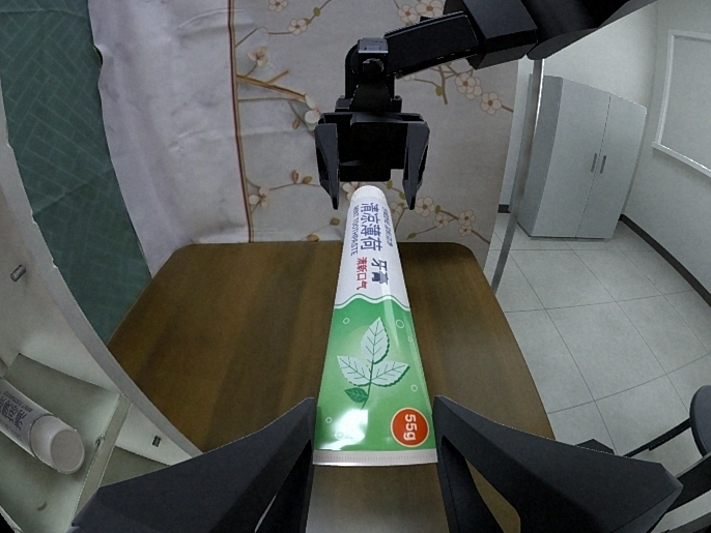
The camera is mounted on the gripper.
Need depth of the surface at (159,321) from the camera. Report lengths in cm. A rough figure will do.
Approx. 40 cm

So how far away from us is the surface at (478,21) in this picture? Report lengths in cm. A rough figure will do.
Approx. 24 cm

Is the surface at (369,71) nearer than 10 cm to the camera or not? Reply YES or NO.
NO

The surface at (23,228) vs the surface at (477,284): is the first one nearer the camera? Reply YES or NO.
YES

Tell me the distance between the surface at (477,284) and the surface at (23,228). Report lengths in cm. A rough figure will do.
Approx. 52 cm

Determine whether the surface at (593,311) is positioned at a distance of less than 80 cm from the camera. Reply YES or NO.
NO

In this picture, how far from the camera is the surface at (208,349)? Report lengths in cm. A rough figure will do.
Approx. 36 cm

